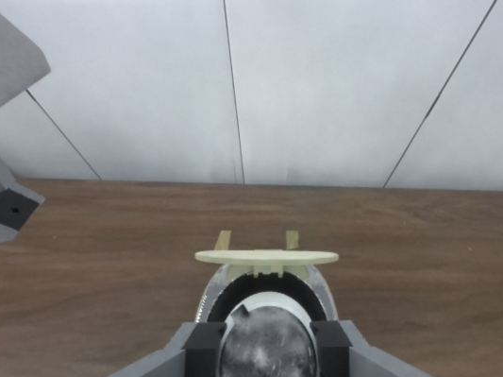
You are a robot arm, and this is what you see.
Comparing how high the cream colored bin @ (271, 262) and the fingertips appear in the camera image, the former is higher.
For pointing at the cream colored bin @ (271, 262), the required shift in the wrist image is up.
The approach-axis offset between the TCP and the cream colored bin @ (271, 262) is 0.028 metres.
